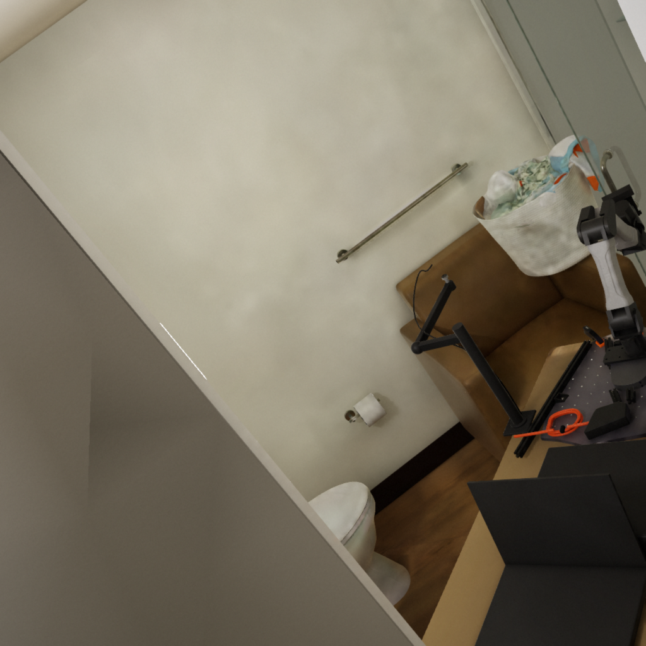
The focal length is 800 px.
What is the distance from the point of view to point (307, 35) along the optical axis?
10.256 ft

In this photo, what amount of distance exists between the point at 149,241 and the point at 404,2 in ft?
4.571

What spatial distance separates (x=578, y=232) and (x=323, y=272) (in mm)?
1352

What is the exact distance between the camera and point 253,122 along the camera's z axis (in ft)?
10.365

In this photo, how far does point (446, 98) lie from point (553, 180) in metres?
0.647

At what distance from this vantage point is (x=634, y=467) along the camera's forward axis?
1.874m

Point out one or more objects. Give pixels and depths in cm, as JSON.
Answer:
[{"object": "toilet paper roll", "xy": [368, 407], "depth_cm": 350.8}, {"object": "white laundry basket", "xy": [556, 230], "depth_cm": 300.1}, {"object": "black power brick", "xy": [621, 412], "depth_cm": 212.5}]

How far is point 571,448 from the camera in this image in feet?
6.742

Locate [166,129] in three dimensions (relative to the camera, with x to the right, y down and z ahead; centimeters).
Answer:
(-60.2, -74.5, 308.1)

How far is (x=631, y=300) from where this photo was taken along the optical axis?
2251mm

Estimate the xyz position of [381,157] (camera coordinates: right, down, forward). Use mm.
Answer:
(243, -691, 3336)

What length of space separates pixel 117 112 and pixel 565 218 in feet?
5.669

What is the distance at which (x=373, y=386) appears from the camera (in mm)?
3610

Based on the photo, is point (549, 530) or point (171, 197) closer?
point (549, 530)

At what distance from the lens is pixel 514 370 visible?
3.179 metres

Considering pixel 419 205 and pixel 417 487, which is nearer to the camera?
pixel 419 205

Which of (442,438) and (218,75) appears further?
(442,438)

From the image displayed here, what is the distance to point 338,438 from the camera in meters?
3.634
